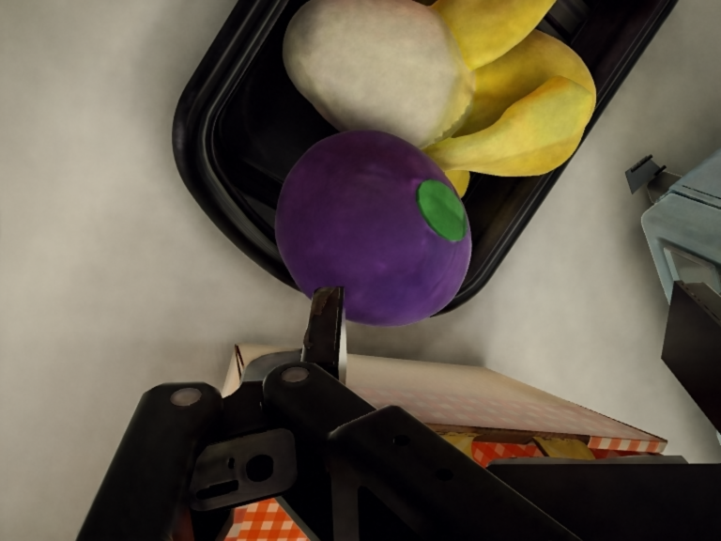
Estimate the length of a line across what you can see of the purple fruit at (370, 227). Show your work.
True size: about 7.1 cm
Edge pixels: (285, 179), (463, 280)
Size in pixels = sqrt((463 - 285)^2 + (280 - 179)^2) = 205 px
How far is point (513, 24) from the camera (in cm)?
22.9
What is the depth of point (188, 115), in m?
0.221
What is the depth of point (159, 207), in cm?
26.1
